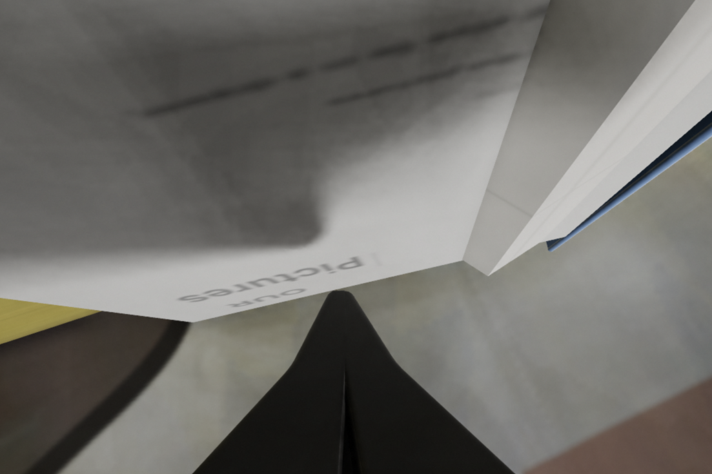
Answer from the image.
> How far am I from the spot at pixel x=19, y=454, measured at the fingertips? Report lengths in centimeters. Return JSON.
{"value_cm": 16.7}
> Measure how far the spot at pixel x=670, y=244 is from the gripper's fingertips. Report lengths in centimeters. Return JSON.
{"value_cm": 22.5}
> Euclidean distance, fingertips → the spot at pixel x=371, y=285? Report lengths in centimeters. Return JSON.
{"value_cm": 13.6}
